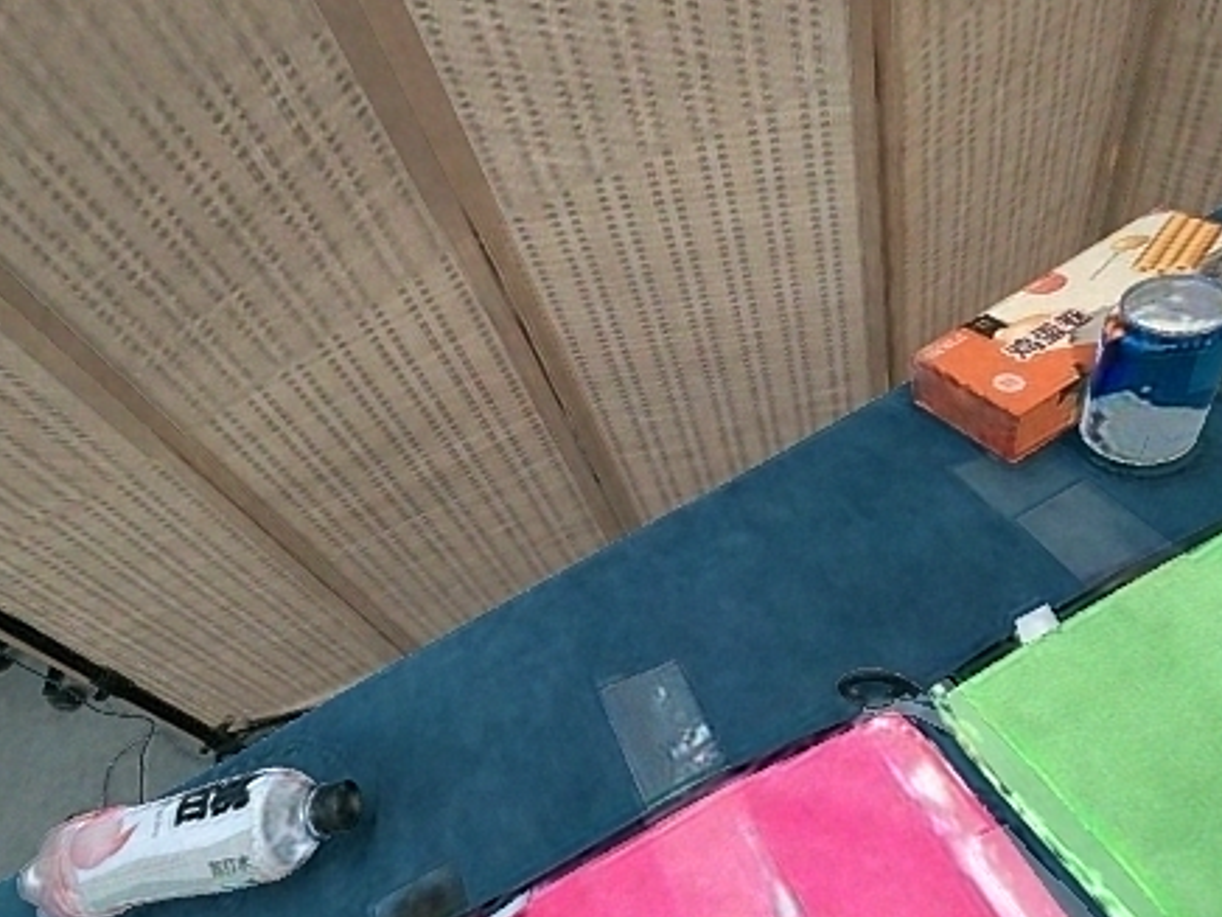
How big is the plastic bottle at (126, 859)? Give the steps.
Physical size ≈ 18.5 cm
Opposite edges: (16, 887), (307, 815)
Apparent size = √((307 - 16)² + (887 - 815)²) = 300 px
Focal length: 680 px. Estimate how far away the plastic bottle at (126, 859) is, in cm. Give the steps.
Depth = focal length × physical size / apparent size = 680 × 18.5 / 300 = 41.9 cm
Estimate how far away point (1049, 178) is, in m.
1.079
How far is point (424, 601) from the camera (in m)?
1.184
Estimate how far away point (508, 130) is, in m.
0.653
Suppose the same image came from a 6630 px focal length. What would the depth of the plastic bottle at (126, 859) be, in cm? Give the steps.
Depth = focal length × physical size / apparent size = 6630 × 18.5 / 300 = 408.9 cm
